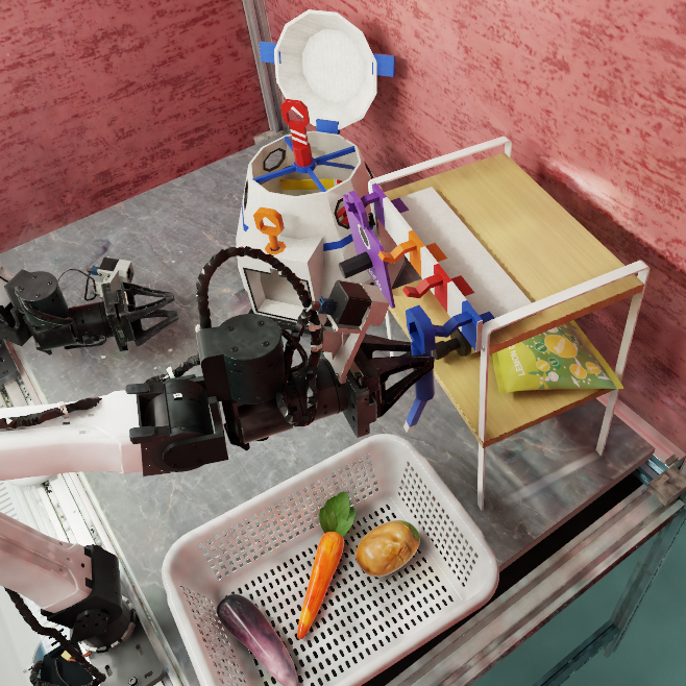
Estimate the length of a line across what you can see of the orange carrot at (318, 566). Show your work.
Real size ≈ 17.3 cm
Opposite edges: (299, 620), (345, 492)
Size in pixels = √((345 - 299)² + (620 - 492)²) = 136 px
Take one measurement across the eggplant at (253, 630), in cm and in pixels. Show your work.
Real size ≈ 13.1 cm
Opposite edges: (223, 599), (297, 674)
Size in pixels = √((297 - 223)² + (674 - 599)²) = 105 px
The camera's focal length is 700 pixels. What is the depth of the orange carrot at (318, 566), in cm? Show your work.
Distance = focal length · real size / size in pixels = 700 · 17.3 / 136 = 89.0 cm
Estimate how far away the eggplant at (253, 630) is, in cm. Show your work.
Distance = focal length · real size / size in pixels = 700 · 13.1 / 105 = 87.3 cm
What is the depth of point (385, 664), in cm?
75.4
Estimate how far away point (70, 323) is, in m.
1.033
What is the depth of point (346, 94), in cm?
117.5
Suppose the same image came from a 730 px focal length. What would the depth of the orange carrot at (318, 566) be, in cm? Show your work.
Distance = focal length · real size / size in pixels = 730 · 17.3 / 136 = 92.9 cm
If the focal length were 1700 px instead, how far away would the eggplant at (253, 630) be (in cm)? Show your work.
Distance = focal length · real size / size in pixels = 1700 · 13.1 / 105 = 212.1 cm
